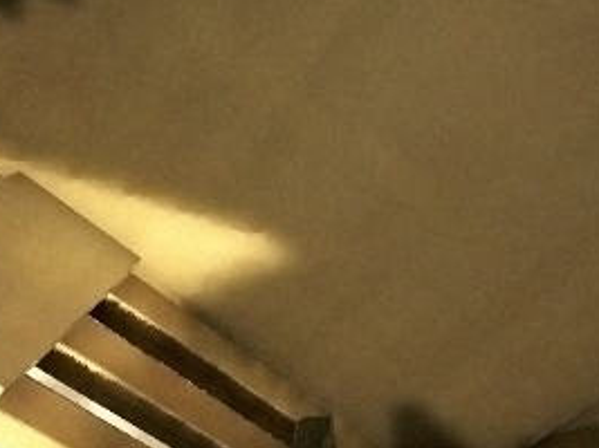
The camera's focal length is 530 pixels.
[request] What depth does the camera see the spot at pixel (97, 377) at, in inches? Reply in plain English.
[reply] Around 4.3 inches.
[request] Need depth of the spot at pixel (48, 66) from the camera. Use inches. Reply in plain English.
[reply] About 4.8 inches.
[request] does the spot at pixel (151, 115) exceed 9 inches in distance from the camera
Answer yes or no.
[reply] no
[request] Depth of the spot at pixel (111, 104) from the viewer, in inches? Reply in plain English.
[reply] Somewhere near 4.8 inches.
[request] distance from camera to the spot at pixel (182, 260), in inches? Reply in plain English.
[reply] It's 5.2 inches away.
